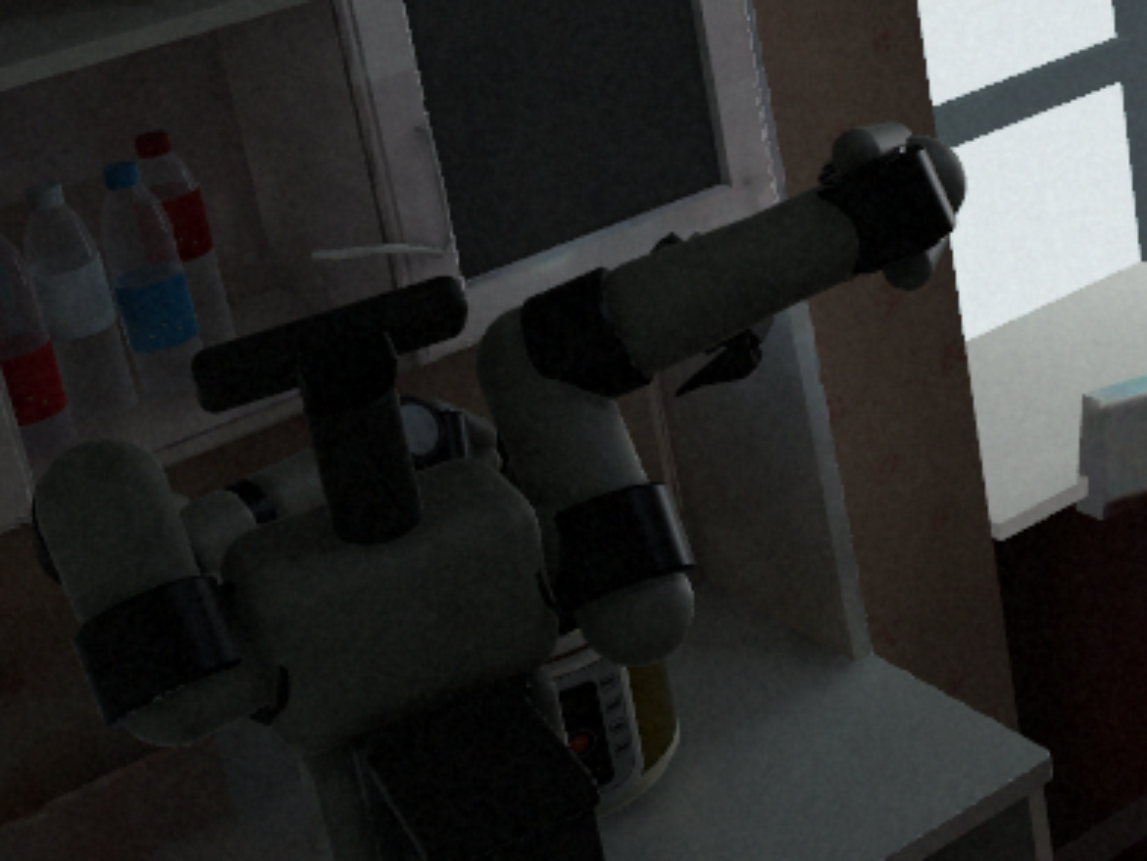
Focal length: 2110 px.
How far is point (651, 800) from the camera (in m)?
2.056
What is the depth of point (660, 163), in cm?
200.4
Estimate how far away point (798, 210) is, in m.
1.421
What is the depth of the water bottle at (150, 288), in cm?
188.6
